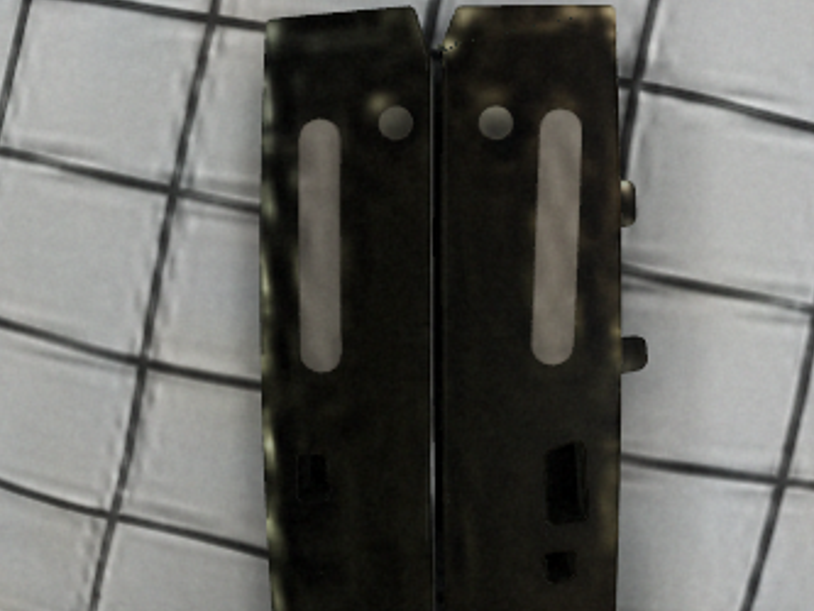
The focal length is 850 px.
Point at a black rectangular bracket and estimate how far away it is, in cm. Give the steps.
Pixel: (519, 387)
Opposite edges: (442, 442), (620, 441)
Apparent size = √((620 - 442)² + (442 - 441)²) = 178 px
Physical size ≈ 3.1 cm
Depth = focal length · physical size / apparent size = 850 · 3.1 / 178 = 14.8 cm
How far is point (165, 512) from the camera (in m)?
0.165
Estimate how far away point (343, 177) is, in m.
0.146
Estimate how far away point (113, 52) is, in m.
0.172
